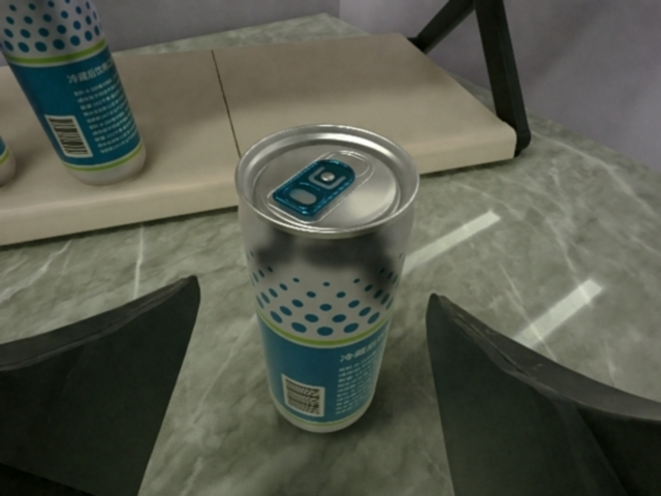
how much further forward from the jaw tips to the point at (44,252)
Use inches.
approximately 3.3 in
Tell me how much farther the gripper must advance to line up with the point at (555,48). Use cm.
approximately 36.1 cm
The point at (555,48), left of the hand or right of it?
right
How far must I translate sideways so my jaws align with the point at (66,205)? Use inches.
6.8 in left
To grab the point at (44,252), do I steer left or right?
left
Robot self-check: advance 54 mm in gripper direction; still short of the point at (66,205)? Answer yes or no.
yes
